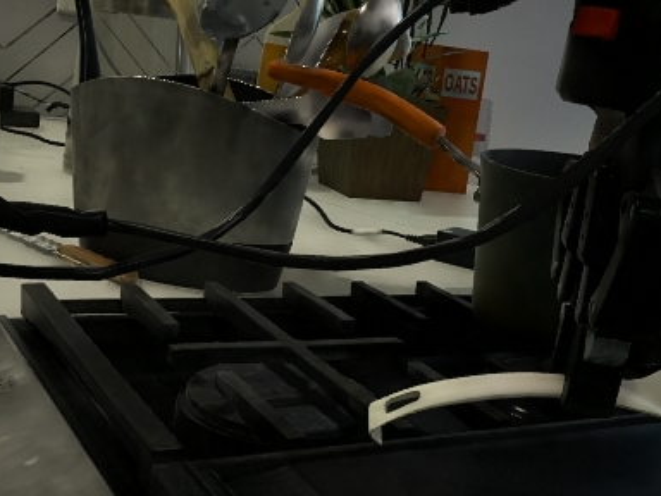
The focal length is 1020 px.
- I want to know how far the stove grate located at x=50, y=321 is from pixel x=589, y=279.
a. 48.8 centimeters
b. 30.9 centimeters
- b
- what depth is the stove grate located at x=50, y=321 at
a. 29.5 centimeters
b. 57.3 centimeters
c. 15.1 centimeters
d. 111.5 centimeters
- b
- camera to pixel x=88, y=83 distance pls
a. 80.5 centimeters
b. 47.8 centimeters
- a
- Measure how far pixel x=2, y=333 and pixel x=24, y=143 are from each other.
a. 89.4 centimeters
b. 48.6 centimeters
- a
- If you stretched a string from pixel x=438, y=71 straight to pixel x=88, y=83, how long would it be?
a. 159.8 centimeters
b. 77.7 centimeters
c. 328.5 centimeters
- b
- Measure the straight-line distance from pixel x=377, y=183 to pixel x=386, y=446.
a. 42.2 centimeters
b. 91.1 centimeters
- b
